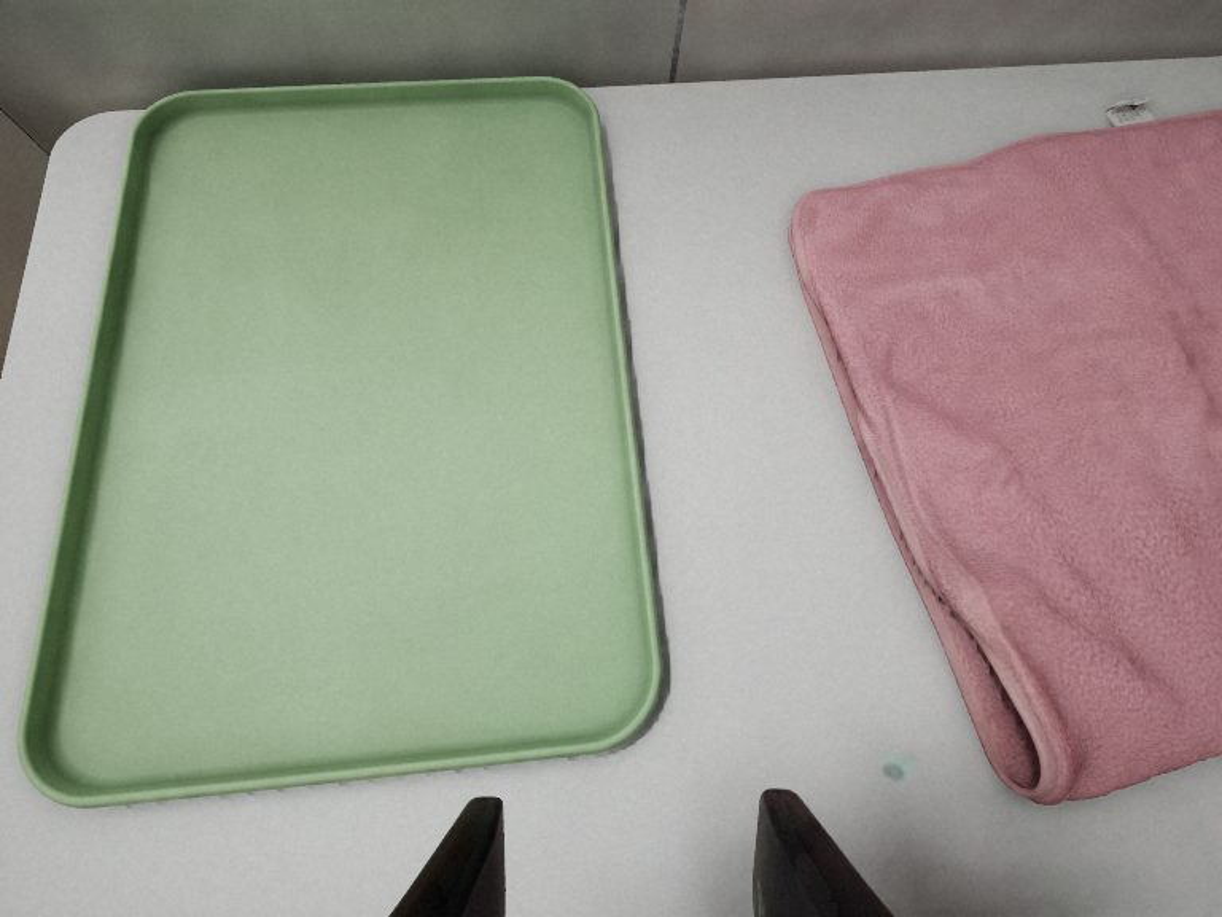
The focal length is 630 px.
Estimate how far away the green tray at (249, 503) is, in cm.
29.9
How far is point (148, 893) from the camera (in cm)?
25.0
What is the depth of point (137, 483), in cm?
30.0
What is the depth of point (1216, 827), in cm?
27.1
